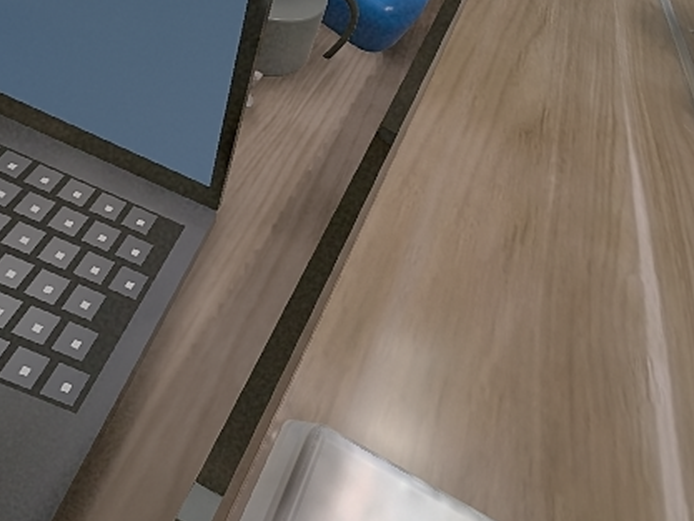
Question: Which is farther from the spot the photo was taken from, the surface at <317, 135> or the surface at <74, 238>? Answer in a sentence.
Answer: The surface at <317, 135> is further.

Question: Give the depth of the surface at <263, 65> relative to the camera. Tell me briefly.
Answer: 303 millimetres from the camera.

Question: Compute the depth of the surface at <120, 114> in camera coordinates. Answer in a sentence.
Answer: It's 175 millimetres away.

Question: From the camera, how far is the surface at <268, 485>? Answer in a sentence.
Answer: The camera is 97 millimetres from the surface at <268, 485>.

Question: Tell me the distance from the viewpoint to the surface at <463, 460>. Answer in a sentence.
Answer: The depth is 150 millimetres.

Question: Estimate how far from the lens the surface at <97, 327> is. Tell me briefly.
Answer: Depth: 166 millimetres.

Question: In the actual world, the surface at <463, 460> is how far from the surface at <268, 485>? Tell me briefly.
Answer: Estimated: 85 millimetres.

